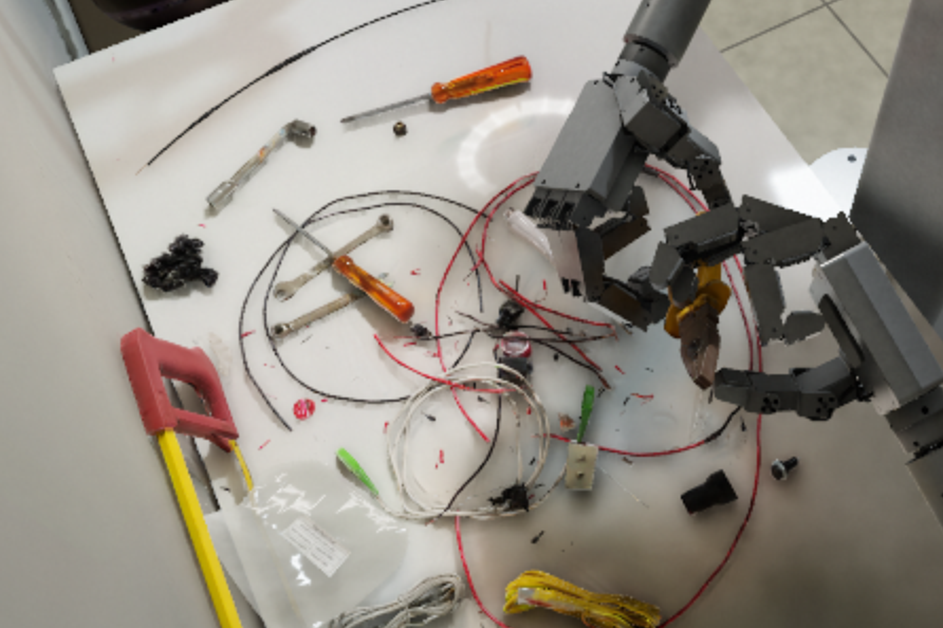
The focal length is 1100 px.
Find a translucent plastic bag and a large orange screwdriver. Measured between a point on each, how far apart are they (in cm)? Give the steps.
Translucent plastic bag: at (335, 544), depth ≈ 95.2 cm
Large orange screwdriver: at (514, 70), depth ≈ 118.6 cm
Difference in the image plane ≈ 47.5 cm
Depth difference = 118.6 − 95.2 = 23.4 cm
Total distance = √(difference in the image plane² + depth difference²) = √(47.5² + 23.4²) = 53.0 cm
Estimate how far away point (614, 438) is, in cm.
100.9
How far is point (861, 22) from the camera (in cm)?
220.4
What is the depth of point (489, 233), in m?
1.118
